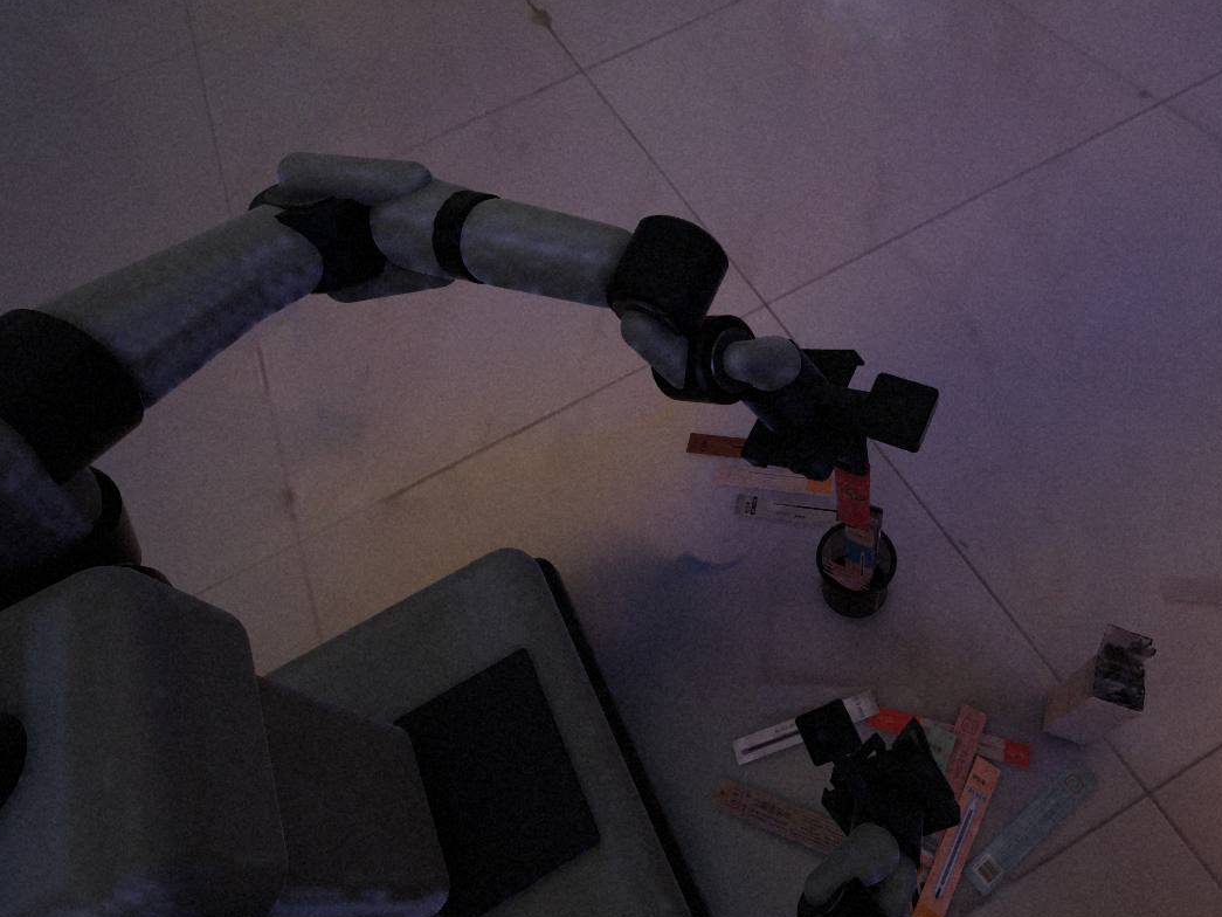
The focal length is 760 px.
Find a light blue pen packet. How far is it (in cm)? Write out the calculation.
Position in the image: (1068, 795)
Edges: (974, 883), (1087, 770)
Apparent size = √((1087 − 974)² + (883 − 770)²) = 160 px
Physical size ≈ 17.1 cm
Distance = focal length × physical size ÷ apparent size = 760 × 17.1 ÷ 160 = 81.2 cm
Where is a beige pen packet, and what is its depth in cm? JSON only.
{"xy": [738, 794], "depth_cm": 85.4}
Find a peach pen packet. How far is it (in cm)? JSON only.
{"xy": [927, 904], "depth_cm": 76.7}
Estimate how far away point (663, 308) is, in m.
0.448
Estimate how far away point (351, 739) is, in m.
0.619
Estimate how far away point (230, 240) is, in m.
0.503
